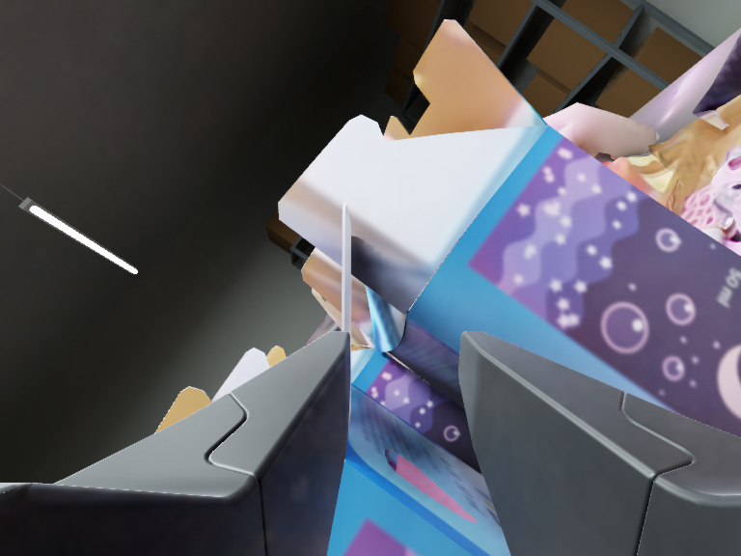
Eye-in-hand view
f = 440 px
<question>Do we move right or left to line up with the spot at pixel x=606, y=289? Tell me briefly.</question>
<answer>The spot at pixel x=606, y=289? right.</answer>
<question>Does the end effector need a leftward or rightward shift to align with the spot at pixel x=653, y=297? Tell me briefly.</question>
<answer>From what I can see, right.</answer>
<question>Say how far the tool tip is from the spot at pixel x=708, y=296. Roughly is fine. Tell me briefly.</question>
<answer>About 14 centimeters.</answer>
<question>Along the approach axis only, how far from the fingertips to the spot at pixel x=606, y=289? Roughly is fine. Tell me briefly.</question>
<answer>7 centimeters more.</answer>
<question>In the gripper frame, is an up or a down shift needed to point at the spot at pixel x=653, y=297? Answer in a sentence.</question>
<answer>It's down.</answer>
